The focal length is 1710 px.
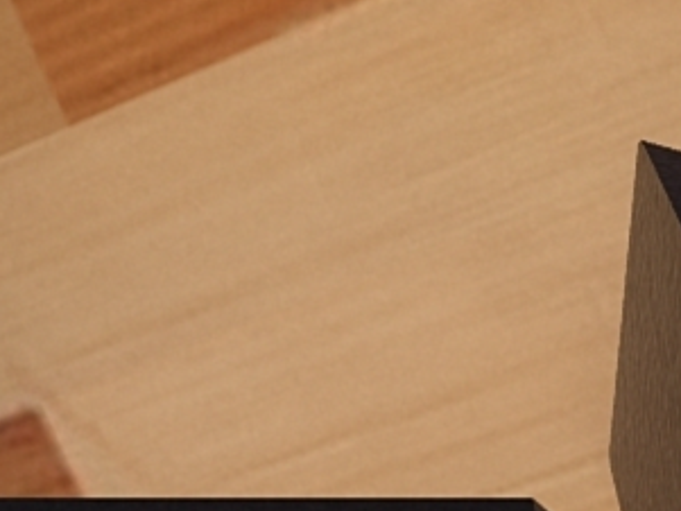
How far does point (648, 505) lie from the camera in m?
0.109

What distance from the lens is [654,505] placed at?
106 millimetres

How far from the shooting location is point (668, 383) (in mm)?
102

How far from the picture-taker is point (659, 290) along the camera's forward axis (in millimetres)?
104

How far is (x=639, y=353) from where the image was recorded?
111 mm
